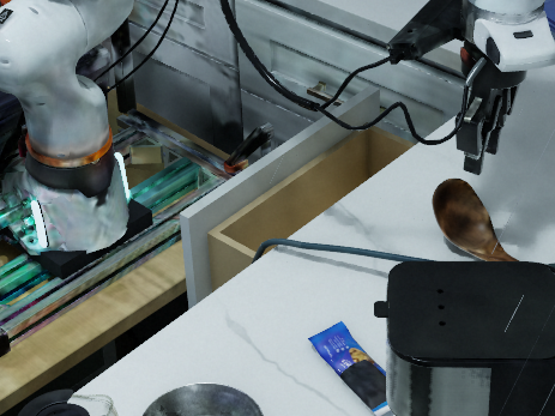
**depth from camera for the blue packet at [362, 374]
1) 5.0 ft
2) 3.6 ft
3) 7.1 ft**
1)

**What distance is the dark cable at [350, 249] from the camera at?
1) 3.7 ft
2) 5.5 ft
3) 2.5 ft**
2)

**Which is further off, the spot at pixel [314, 35] or the dark brown wooden ladle at [463, 216]?
1) the dark brown wooden ladle at [463, 216]
2) the spot at pixel [314, 35]**
2)

**what is distance of the spot at pixel [338, 11] to the camera
1) 7.3 ft
2) 4.4 ft**
1)

**Give the 3D distance separating the dark brown wooden ladle at [463, 216] and the dark cable at [350, 249].
1) 0.5 ft
2) 0.2 ft**
1)

